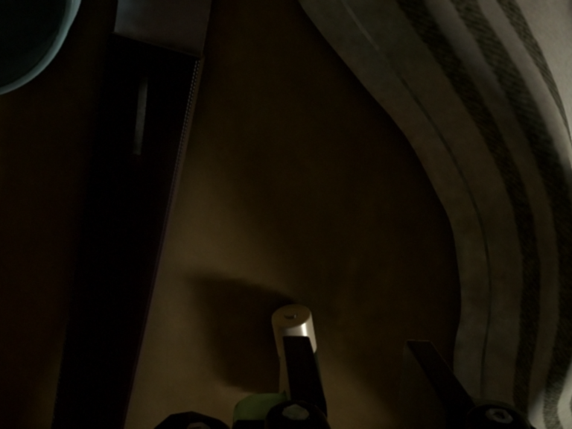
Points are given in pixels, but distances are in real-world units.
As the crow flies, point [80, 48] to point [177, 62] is 3.5 cm.
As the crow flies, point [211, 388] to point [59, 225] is 8.7 cm.
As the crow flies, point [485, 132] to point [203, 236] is 10.4 cm.
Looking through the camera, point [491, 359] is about 19.9 cm away.
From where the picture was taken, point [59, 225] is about 22.3 cm away.
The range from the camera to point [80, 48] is 19.4 cm.
